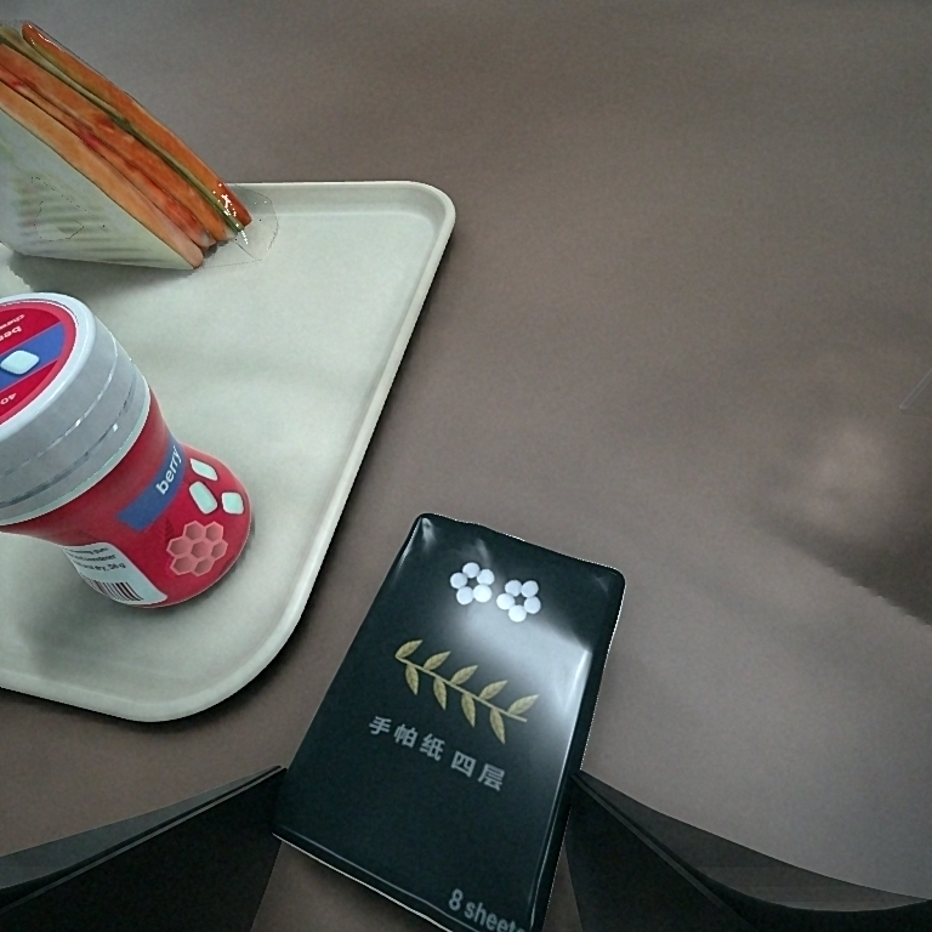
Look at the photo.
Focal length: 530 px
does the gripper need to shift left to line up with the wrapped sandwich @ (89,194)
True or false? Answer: True.
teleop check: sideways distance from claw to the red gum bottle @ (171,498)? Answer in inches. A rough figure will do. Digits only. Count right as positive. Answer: -3
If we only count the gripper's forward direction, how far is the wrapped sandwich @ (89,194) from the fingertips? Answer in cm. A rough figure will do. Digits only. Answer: 19
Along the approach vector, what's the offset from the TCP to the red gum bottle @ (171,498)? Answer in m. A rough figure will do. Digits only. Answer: 0.06
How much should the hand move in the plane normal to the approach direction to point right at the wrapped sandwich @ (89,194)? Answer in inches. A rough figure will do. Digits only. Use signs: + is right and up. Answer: [-6, 5]
